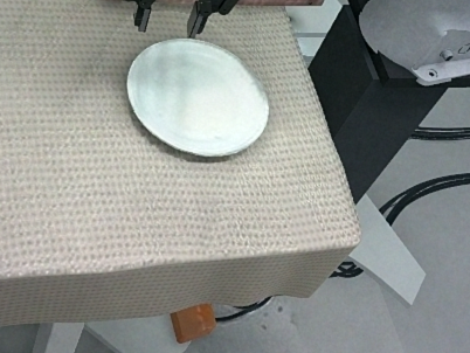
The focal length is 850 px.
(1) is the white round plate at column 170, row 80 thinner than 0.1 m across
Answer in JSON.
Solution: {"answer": false}
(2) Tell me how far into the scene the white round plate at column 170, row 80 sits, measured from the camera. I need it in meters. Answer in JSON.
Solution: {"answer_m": 1.053}
